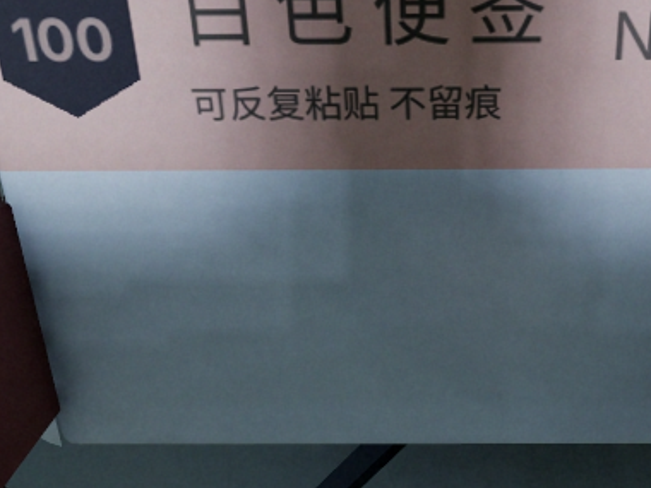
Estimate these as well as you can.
distance from camera to the spot at pixel (535, 322) in cm? Round it. Don't use digits.
=> Seven centimetres.
Estimate, in the real 3D scene, the distance from the spot at pixel (559, 235) to the spot at pixel (340, 115). Give it in cm. Round it. Don't use digits.
=> Two centimetres.
the depth at the spot at pixel (131, 348) in cm? Round it. Don't use digits.
=> Eight centimetres.
I'd like the distance from the camera to the spot at pixel (518, 413). Give it in cm. Round it. Don't use digits.
=> Seven centimetres.
Distance between the spot at pixel (131, 348) and the spot at pixel (535, 322) please
Give it in cm. Round it. Don't use digits.
=> Four centimetres.
Give me the range from the camera to the spot at pixel (340, 115). Give it in cm. Round it. Don't use digits.
=> Seven centimetres.
How far away from the viewer does the spot at pixel (583, 302) sit in cm? Round it. Don't use digits.
=> Seven centimetres.
